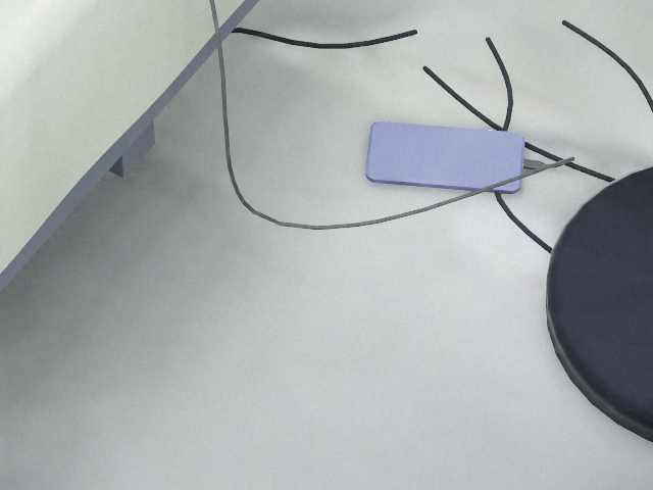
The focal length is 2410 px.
measured depth of the smartphone cable located at column 540, row 165	2.6m
spatial distance the smartphone cable located at column 540, row 165 to the surface at column 118, row 139	0.5m
depth of the surface at column 21, row 218	2.2m
depth of the surface at column 46, row 154	2.2m
3D dist the surface at column 606, row 345 to the surface at column 88, row 111	0.6m
the surface at column 101, row 21 depth estimate	2.1m
